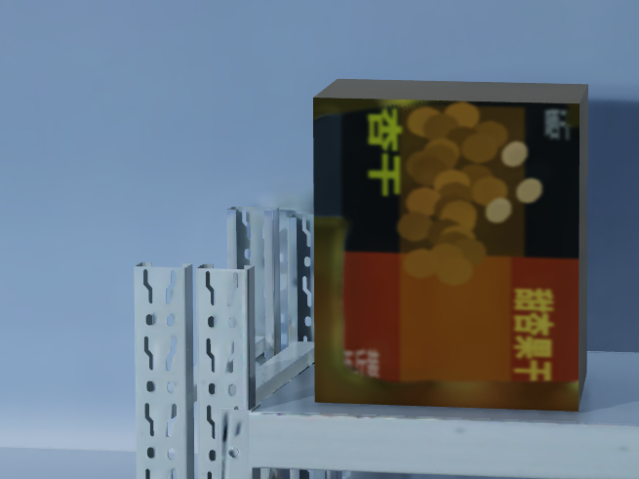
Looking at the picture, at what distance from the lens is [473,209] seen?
3.101 meters

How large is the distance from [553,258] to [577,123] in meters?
0.121

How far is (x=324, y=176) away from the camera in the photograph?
10.255 feet

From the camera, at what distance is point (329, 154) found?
122.92 inches

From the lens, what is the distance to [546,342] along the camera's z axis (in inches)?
122.14

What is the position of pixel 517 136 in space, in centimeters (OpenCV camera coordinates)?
(17.3, -9.0, 308.4)

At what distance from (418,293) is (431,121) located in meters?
0.153

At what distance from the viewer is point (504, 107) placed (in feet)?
10.114

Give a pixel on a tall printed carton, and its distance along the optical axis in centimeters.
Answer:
(417, 184), 310.9 centimeters

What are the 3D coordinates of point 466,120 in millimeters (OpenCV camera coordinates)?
(129, -104, 3091)

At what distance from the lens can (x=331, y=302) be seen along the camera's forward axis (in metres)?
3.140

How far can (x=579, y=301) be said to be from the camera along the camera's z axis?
121.89 inches

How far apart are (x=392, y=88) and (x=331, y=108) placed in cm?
11.6

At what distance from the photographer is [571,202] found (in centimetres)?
308.1

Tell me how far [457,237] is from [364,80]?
0.254 m
